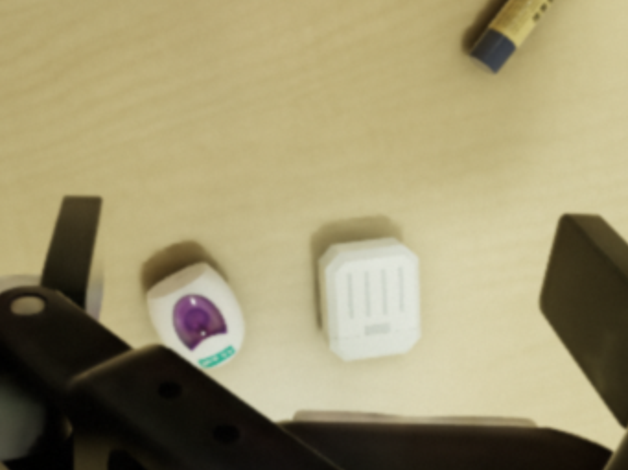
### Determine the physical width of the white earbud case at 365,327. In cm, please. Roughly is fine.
5 cm

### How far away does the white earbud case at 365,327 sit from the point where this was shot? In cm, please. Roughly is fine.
39 cm

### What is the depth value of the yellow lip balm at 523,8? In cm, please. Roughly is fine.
37 cm

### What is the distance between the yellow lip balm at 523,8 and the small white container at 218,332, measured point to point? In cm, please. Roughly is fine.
20 cm

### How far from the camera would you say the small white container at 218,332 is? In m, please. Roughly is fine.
0.38 m

